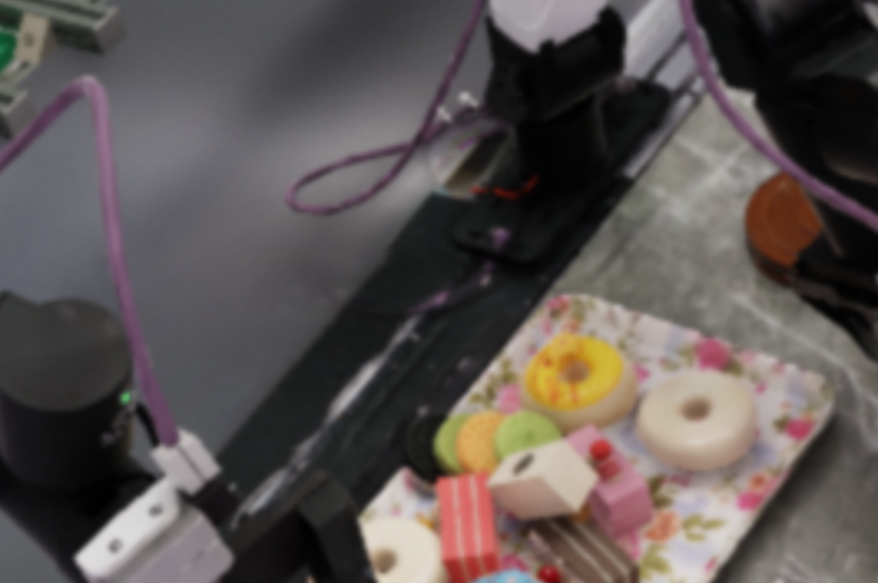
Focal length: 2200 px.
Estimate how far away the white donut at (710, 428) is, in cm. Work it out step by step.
Real size ≈ 7.3 cm
Edges: (636, 420), (757, 420)
Size in the image = 757 − 636 = 121 px
Depth = focal length × real size / size in the image = 2200 × 7.3 / 121 = 132.7 cm
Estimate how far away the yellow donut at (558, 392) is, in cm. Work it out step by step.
Real size ≈ 7.1 cm
Edges: (534, 355), (625, 413)
Size in the image = √((625 − 534)² + (413 − 355)²) = 108 px
Depth = focal length × real size / size in the image = 2200 × 7.1 / 108 = 144.6 cm
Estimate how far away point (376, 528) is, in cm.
132.4
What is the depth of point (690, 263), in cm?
148.3
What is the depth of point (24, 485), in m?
0.930
